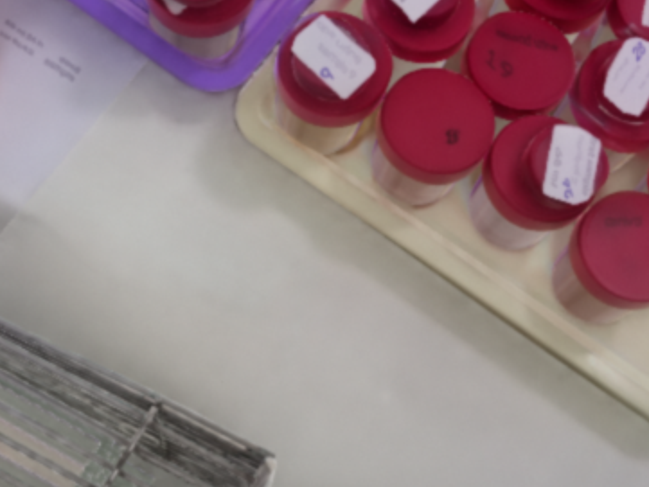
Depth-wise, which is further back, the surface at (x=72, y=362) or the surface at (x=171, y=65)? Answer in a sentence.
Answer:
For the surface at (x=72, y=362) versus the surface at (x=171, y=65), the deeper object is the surface at (x=171, y=65).
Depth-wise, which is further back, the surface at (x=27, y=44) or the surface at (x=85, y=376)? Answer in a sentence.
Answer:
For the surface at (x=27, y=44) versus the surface at (x=85, y=376), the deeper object is the surface at (x=27, y=44).
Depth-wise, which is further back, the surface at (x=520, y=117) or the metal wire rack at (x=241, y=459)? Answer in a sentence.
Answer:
For the surface at (x=520, y=117) versus the metal wire rack at (x=241, y=459), the deeper object is the surface at (x=520, y=117).
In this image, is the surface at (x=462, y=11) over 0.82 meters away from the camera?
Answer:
No
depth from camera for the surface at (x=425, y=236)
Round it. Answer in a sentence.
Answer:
In camera coordinates, the surface at (x=425, y=236) has a depth of 0.57 meters.
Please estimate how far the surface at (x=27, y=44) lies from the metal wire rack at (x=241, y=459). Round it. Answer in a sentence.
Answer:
The real-world distance between the surface at (x=27, y=44) and the metal wire rack at (x=241, y=459) is approximately 0.28 meters.
